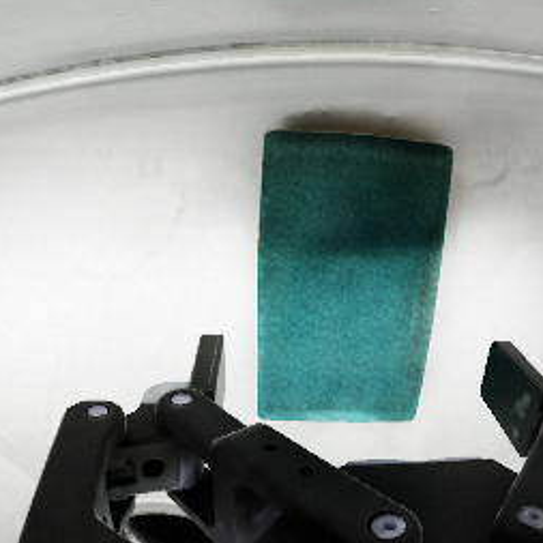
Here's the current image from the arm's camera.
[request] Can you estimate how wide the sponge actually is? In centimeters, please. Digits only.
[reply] 7.1
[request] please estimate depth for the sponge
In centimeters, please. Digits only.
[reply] 19.3
